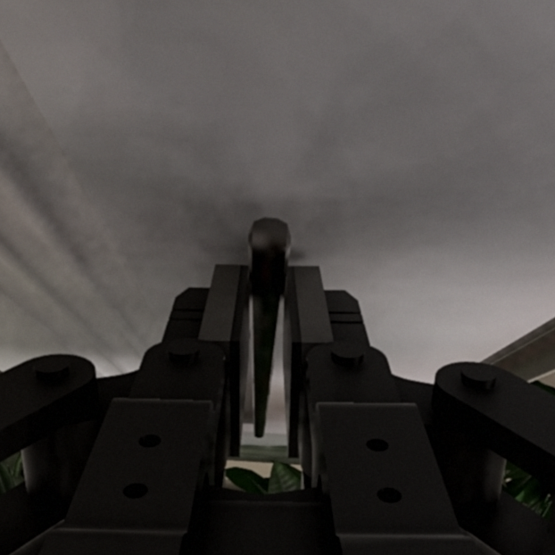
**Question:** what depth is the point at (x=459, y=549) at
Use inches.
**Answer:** 2.7in

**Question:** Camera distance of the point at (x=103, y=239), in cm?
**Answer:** 15.9cm

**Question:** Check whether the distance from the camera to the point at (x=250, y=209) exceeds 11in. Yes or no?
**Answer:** No

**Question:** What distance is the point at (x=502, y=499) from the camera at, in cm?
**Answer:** 11.7cm

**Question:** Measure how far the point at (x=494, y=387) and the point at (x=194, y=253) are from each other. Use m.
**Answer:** 0.073m

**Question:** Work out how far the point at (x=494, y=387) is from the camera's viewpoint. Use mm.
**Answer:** 110mm

